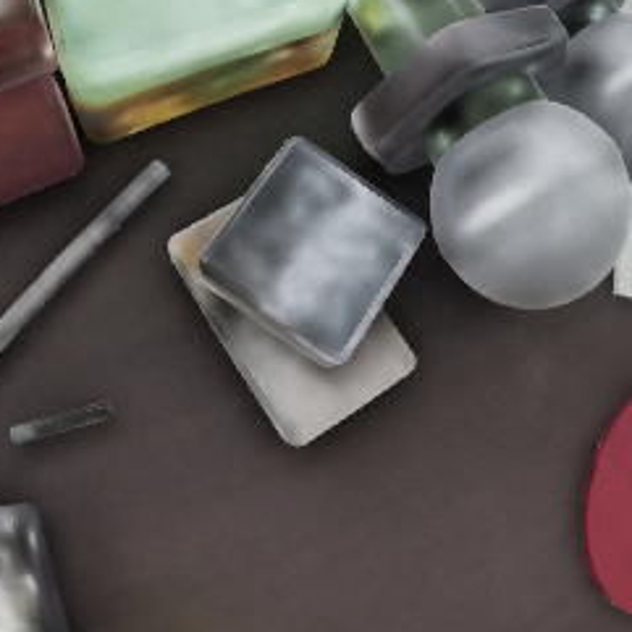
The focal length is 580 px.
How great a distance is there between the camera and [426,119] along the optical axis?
0.142 meters

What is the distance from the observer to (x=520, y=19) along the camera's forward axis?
123mm

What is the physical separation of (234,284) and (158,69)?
0.059 metres

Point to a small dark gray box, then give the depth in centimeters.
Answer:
[300,213], 13.6 centimeters

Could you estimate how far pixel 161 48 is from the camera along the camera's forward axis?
0.129 metres

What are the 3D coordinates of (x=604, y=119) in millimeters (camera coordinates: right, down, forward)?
(82, -52, 142)

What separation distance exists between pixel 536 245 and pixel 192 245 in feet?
0.282

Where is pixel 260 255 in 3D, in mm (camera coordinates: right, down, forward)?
(-13, -14, 133)

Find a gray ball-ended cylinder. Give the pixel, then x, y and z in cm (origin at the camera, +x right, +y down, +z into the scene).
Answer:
(441, 61), at (2.9, -5.7, 12.2)

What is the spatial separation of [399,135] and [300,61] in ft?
0.153

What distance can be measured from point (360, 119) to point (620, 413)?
12.7cm

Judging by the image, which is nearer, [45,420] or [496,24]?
[496,24]

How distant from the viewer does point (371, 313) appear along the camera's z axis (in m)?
0.137

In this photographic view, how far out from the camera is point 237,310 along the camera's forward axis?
149mm

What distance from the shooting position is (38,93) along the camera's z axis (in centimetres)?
13.6

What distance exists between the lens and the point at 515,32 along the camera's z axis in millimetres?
122

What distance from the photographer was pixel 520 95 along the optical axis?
0.436 ft

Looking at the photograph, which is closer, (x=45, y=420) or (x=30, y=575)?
(x=30, y=575)
